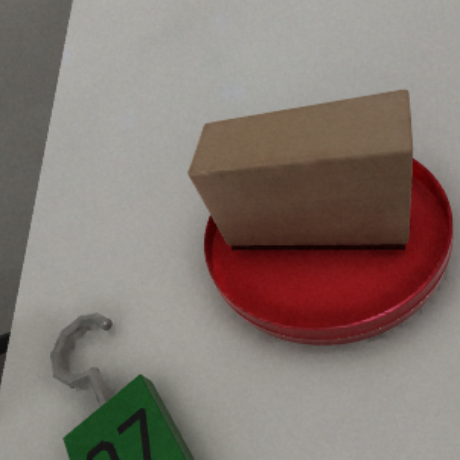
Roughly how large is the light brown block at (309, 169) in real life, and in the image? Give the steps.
Physical size: about 4.4 cm
Opposite edges: (187, 171), (412, 169)
Size in the image = sqrt((412 - 187)^2 + (171 - 169)^2) = 225 px
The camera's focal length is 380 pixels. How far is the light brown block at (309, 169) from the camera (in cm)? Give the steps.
Distance from the camera = focal length * physical size / size in the image = 380 * 4.4 / 225 = 7.4 cm
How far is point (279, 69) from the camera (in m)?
0.169
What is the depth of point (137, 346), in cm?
11.6
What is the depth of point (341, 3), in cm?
17.9
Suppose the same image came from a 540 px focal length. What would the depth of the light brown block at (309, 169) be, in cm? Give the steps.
Distance from the camera = focal length * physical size / size in the image = 540 * 4.4 / 225 = 10.6 cm
